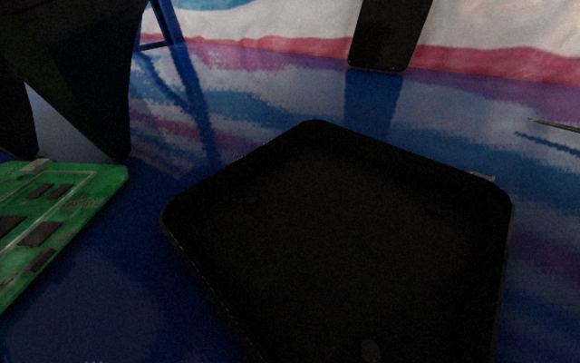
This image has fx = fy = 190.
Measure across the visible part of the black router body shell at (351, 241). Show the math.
Real size ≈ 12.8 cm
Endpoints: (170, 241), (510, 241)
Apparent size = 510 - 170 = 340 px
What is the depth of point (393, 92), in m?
0.207
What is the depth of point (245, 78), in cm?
25.7
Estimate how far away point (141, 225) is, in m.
0.097
